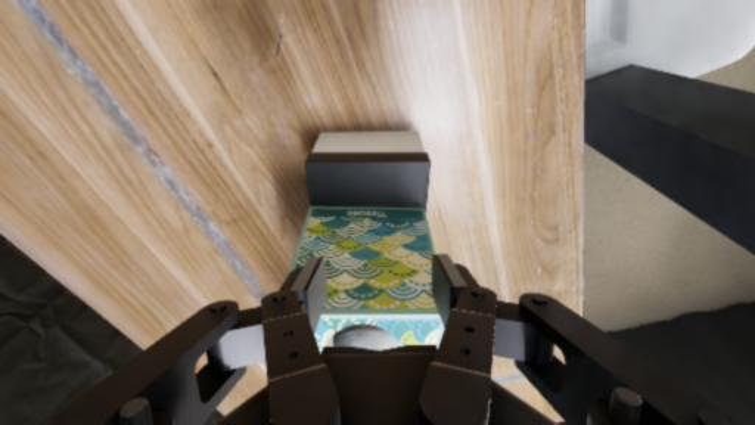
1. teleop check: sideways distance from claw to the white box near (387,140)? Reply in plain English.
0.009 m right.
2. teleop check: sideways distance from claw to the spot at (488,46)? Reply in plain English.
0.107 m right.
3. teleop check: sideways distance from claw to the spot at (348,49)? Reply in plain English.
0.028 m left.
4. teleop check: sideways distance from claw to the spot at (538,278)? Reply in plain English.
0.240 m right.
5. Estimate the sideways and vertical offset of the black lid from the gripper's line of sight. Reply in plain English.
Translate 0.003 m left and 0.022 m up.
6. What vertical correction in the tool frame aligns the tool tip with the white box near (387,140)? Reply in plain English.
Estimate: 0.059 m up.
7. On the wrist camera, does the arm need to shift up or down to be pointed dead at the spot at (538,278)? Reply in plain English.
Down, toward the spot at (538,278).
